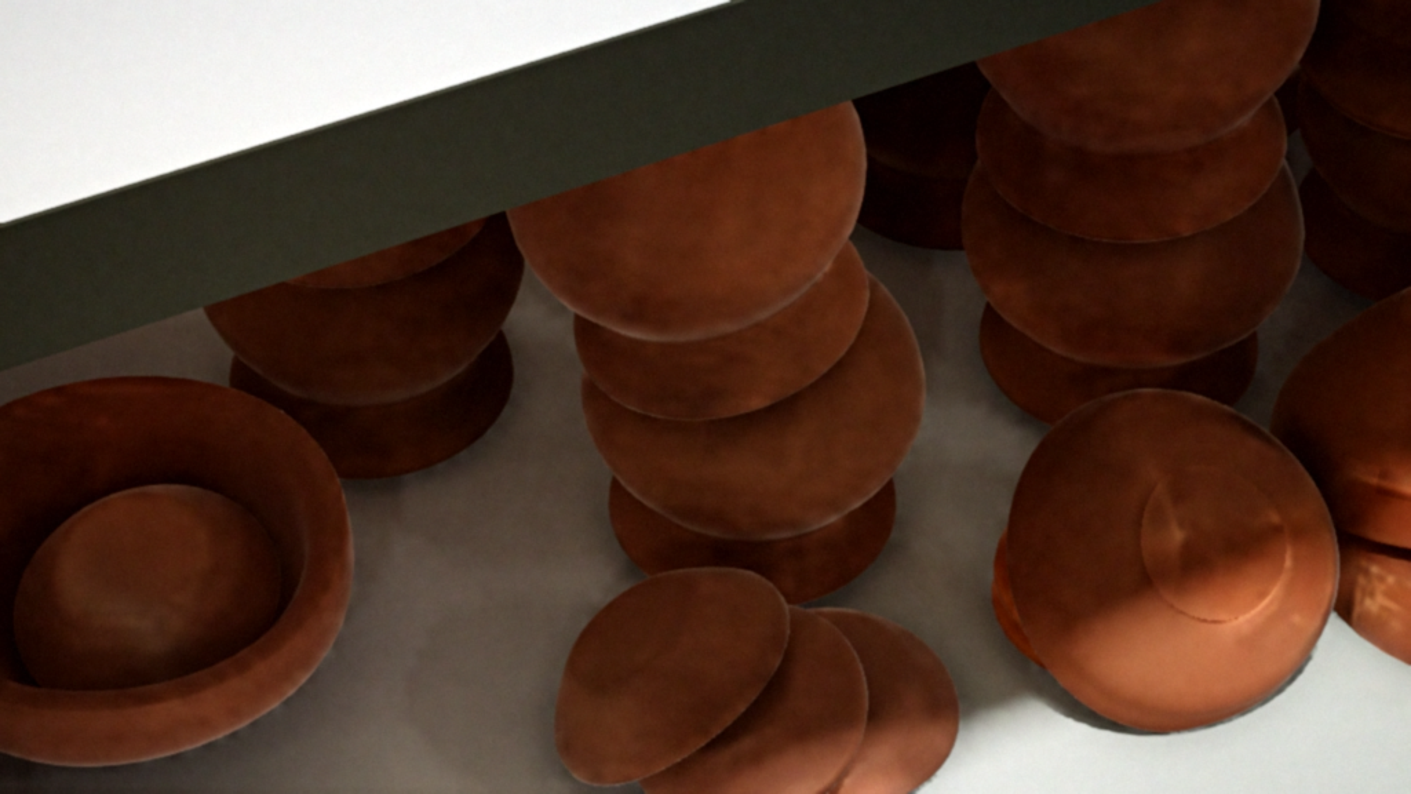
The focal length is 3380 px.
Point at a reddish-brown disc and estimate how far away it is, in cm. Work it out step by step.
Location: (696, 638)
Endpoints: (558, 752), (770, 582)
Span in the image = sqrt((770 - 558)**2 + (752 - 582)**2) = 272 px
Actual span ~ 6.6 cm
Depth = focal length * actual span / span in the image = 3380 * 6.6 / 272 = 82.0 cm
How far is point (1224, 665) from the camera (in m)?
0.823
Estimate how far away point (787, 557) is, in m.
0.860
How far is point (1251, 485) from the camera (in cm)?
83.1
